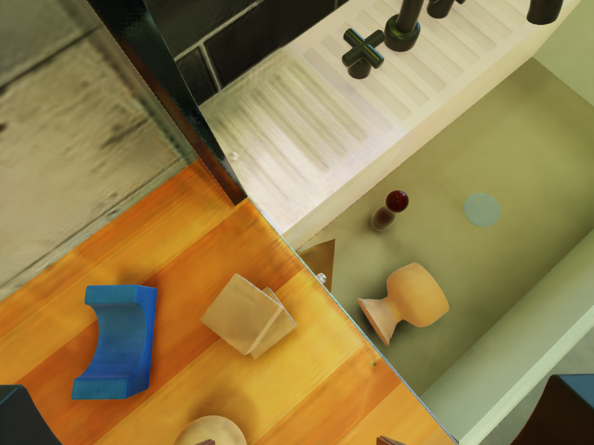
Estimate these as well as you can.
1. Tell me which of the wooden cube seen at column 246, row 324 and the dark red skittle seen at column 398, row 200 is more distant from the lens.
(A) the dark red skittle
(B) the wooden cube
(A)
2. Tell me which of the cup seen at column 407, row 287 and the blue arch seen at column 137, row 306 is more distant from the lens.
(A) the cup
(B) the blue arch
(A)
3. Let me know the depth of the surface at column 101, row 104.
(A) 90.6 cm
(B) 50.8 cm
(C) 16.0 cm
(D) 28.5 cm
(C)
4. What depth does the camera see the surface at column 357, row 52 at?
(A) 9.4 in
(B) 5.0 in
(A)
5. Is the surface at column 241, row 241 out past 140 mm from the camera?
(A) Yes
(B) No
(A)
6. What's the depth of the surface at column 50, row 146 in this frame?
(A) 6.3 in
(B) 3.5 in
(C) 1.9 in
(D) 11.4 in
(A)
